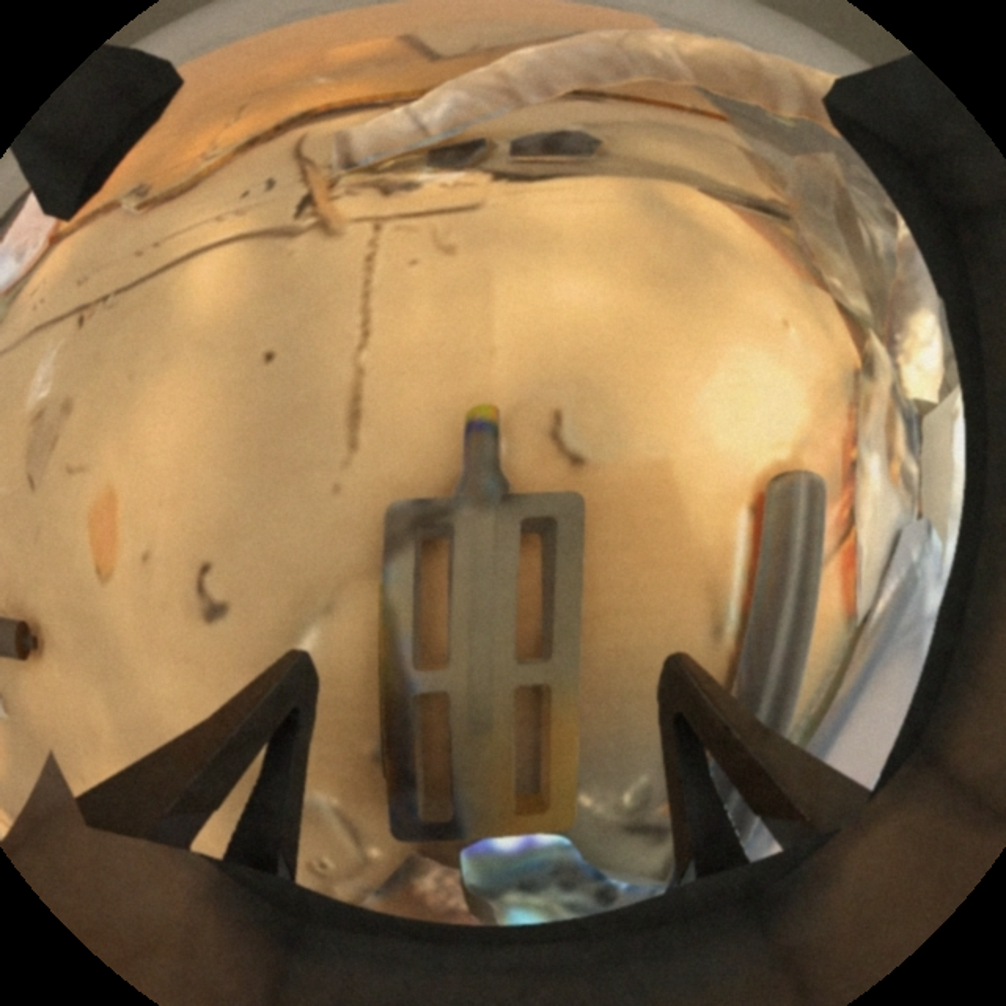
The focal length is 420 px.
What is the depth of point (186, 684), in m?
0.127
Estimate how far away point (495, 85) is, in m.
0.144
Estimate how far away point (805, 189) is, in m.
0.179
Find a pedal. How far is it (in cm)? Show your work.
Location: (494, 514)
Edge pixels: (379, 623), (581, 623)
Size in pixels = 581 - 379 = 202 px
Physical size ≈ 6.0 cm
Depth = focal length * physical size / size in pixels = 420 * 6.0 / 202 = 12.5 cm
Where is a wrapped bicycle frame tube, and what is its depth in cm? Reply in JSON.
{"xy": [662, 54], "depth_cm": 11.3}
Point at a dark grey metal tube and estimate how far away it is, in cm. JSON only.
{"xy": [782, 651], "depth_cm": 11.9}
